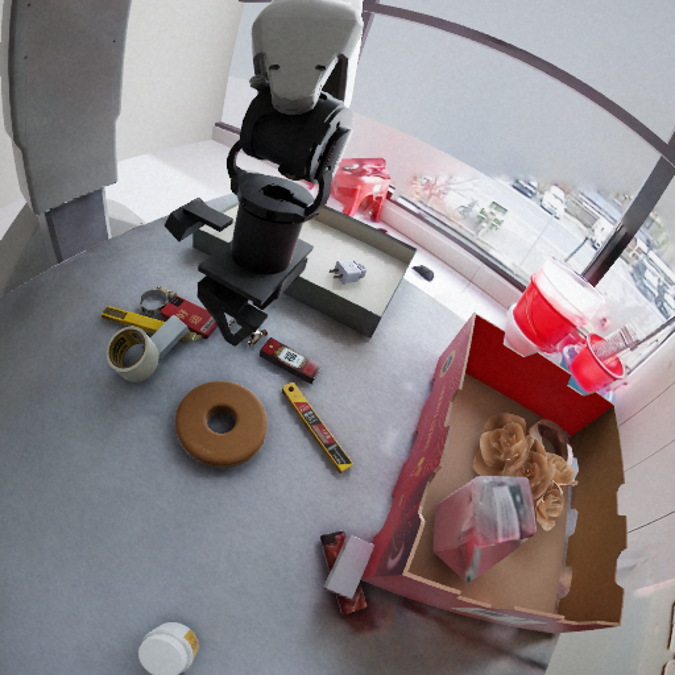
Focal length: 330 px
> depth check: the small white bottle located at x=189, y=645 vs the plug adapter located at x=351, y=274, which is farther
The plug adapter.
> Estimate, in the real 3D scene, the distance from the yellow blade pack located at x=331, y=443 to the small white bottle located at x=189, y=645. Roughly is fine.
22 centimeters.
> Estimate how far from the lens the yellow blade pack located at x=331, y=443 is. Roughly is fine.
31 centimeters.
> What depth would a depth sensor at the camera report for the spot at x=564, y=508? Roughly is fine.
32 centimeters.
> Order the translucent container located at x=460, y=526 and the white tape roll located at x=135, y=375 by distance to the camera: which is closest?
The translucent container.
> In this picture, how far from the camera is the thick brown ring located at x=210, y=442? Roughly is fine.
26 centimeters.
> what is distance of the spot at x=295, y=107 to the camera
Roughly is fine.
17 centimeters.
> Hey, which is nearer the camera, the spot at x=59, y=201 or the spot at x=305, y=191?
The spot at x=305, y=191.
